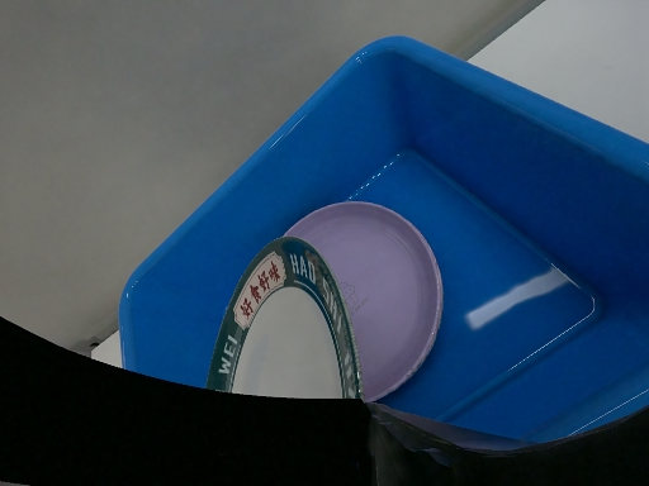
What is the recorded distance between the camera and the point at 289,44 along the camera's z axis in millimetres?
304

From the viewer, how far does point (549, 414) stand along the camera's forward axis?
5.32 inches

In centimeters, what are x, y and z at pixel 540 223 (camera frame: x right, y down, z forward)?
(17.0, -1.5, 23.3)

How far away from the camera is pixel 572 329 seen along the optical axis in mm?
226

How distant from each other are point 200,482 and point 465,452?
3.2 cm

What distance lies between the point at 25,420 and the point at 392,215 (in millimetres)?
288

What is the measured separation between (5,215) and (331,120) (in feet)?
1.248

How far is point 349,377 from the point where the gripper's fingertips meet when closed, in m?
0.015

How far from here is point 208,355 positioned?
1.123ft

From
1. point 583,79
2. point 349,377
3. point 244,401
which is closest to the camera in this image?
point 244,401

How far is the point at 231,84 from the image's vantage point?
0.312m

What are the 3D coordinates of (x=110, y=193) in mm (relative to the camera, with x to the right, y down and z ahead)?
(-259, -61, 359)

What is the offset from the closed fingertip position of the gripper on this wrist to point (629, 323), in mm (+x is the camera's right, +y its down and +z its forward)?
(170, 2, 85)

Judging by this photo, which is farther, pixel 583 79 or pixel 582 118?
pixel 583 79

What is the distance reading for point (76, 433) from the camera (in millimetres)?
19

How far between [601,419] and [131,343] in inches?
13.69

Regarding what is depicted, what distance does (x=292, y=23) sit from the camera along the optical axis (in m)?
0.290

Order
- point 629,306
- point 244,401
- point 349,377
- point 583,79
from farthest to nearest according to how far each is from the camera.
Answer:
point 583,79, point 629,306, point 349,377, point 244,401

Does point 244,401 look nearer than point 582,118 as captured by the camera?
Yes

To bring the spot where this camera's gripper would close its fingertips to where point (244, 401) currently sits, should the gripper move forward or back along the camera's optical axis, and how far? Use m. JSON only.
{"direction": "back", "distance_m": 0.074}

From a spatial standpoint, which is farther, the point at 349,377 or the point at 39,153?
the point at 39,153

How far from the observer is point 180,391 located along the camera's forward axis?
0.015 m

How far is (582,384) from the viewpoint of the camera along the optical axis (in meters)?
0.142

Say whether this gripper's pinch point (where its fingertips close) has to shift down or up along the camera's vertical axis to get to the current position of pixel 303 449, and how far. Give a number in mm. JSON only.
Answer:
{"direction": "up", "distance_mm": 29}

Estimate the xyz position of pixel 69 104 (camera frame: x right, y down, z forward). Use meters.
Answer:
(-0.238, -0.129, 0.275)

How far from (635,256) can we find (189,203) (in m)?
0.447

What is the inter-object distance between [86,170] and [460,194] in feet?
1.331
